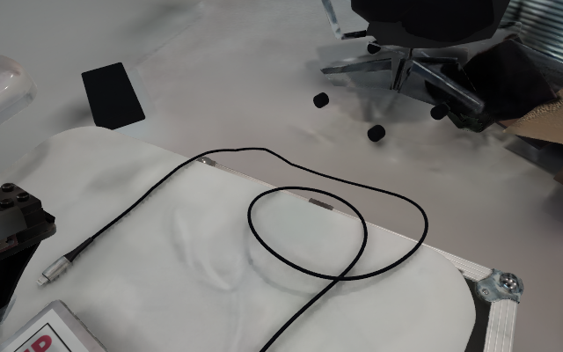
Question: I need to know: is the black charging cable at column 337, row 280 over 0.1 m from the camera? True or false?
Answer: True.

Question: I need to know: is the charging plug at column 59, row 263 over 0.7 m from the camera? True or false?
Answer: False.

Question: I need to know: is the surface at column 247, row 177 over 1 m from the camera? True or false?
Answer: False.

